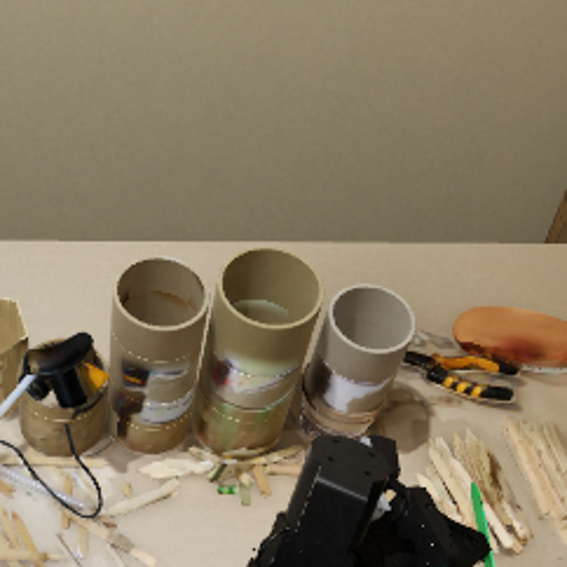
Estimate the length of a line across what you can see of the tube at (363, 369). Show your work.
Actual span ~ 7.8 cm
Edge pixels: (314, 351), (393, 381)
Span in pixels = sqrt((393 - 314)**2 + (381 - 351)**2) = 85 px
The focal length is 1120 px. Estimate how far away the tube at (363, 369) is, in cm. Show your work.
Distance from the camera = focal length * actual span / span in pixels = 1120 * 7.8 / 85 = 102.8 cm
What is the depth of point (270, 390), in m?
1.044
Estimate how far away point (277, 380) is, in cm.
103.5
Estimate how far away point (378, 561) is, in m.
0.806
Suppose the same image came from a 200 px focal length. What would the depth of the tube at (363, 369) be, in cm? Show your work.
Distance from the camera = focal length * actual span / span in pixels = 200 * 7.8 / 85 = 18.4 cm
